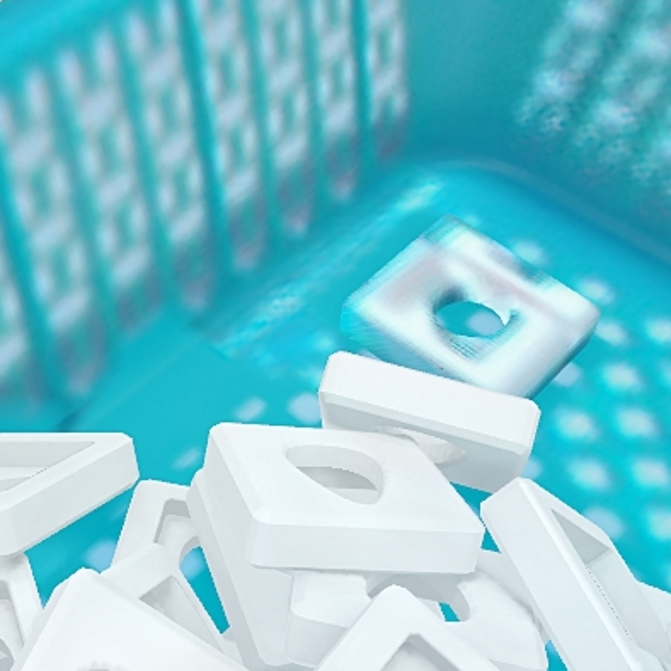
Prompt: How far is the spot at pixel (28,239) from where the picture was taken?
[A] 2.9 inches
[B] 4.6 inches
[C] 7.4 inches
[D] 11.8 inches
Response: C

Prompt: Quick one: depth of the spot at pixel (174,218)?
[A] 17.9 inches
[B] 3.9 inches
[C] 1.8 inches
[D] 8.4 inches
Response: D

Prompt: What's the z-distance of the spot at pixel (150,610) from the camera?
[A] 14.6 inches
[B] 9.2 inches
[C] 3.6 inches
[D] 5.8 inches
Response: D

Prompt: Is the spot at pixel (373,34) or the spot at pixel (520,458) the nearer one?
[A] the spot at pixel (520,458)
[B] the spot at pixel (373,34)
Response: A

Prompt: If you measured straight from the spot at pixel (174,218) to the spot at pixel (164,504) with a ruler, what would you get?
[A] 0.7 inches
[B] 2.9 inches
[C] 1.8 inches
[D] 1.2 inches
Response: C

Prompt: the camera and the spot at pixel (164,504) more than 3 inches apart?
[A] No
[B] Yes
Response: B

